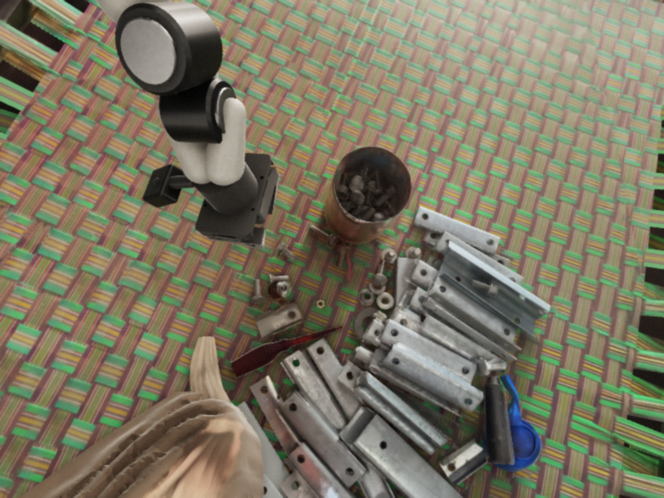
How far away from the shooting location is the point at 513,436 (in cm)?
56.9

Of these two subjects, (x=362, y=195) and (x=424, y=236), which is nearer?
(x=362, y=195)

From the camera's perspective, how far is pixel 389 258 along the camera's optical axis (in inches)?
26.64

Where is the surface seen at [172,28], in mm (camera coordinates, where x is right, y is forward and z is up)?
(-115, 302, 159)

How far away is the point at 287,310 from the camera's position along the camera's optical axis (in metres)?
0.643

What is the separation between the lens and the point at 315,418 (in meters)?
0.578

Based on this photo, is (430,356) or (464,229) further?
(464,229)

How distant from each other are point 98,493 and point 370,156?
52.3 cm

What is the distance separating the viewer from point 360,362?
62.2 centimetres

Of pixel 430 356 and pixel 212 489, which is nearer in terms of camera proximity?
pixel 212 489

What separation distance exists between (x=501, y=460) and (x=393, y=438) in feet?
0.453

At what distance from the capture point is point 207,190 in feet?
1.366

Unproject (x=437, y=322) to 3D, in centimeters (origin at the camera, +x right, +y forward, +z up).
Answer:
(15.2, 60.9, -10.6)

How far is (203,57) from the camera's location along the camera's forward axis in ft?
1.078

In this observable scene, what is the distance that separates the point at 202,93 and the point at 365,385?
0.424 meters

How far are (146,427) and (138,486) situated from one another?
91 mm

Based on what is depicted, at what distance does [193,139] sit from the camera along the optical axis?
1.252 feet
